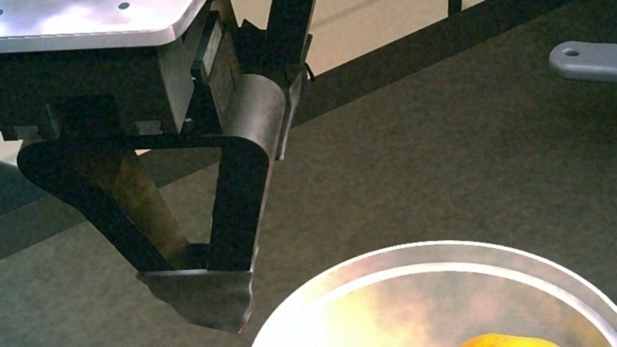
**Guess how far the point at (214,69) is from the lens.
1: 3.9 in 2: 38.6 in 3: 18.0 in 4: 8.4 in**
3

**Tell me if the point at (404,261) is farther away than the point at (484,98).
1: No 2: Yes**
1

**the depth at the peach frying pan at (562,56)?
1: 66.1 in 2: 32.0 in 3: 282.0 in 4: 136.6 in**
2

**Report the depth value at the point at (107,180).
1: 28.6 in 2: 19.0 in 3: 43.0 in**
2

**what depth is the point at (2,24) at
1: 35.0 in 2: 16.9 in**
2

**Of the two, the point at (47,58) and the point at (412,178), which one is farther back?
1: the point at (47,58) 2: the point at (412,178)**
2

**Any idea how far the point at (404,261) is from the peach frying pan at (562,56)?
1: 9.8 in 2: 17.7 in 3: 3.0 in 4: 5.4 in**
4

